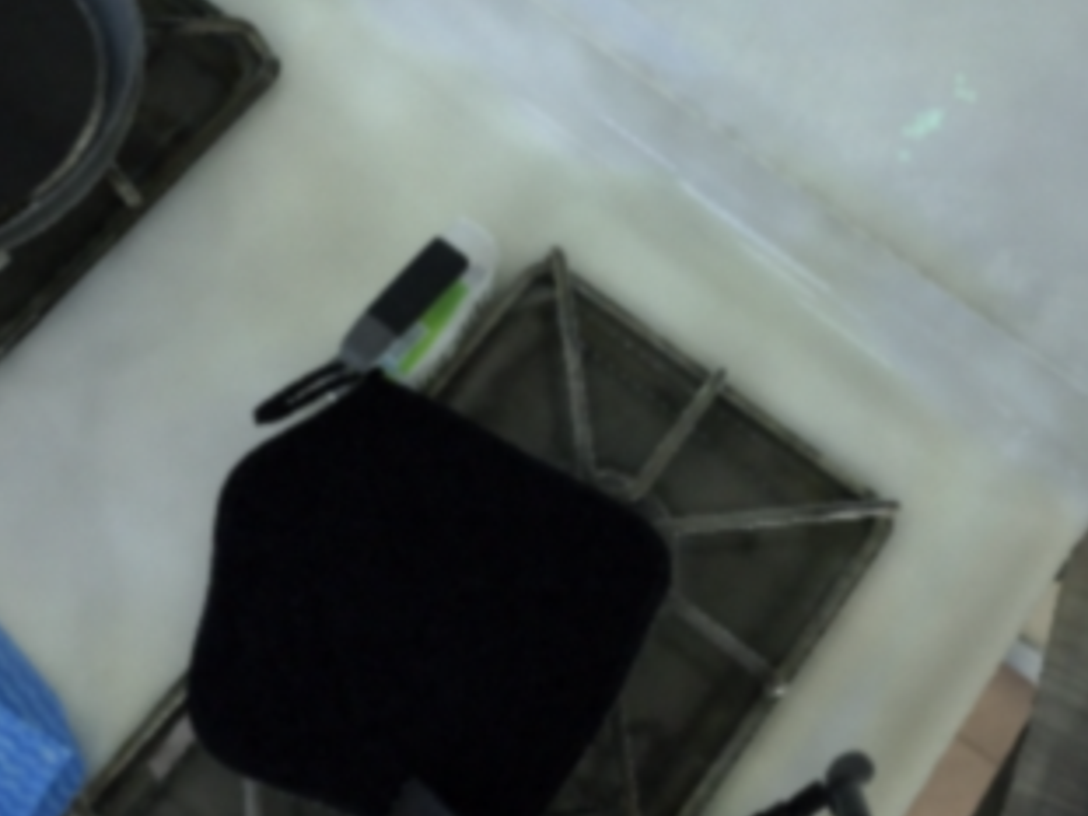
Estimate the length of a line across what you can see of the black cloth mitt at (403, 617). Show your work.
Physical span ≈ 17.4 cm
Edges: (213, 522), (604, 718)
Apparent span = √((604 − 213)² + (718 − 522)²) = 437 px
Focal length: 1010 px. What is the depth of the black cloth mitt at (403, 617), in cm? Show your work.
Distance = focal length × physical span ÷ apparent span = 1010 × 17.4 ÷ 437 = 40.2 cm
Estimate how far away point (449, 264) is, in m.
0.442
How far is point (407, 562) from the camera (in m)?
0.397
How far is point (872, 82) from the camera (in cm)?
33.7
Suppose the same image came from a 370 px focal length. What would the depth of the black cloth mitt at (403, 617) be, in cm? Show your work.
Distance = focal length × physical span ÷ apparent span = 370 × 17.4 ÷ 437 = 14.7 cm
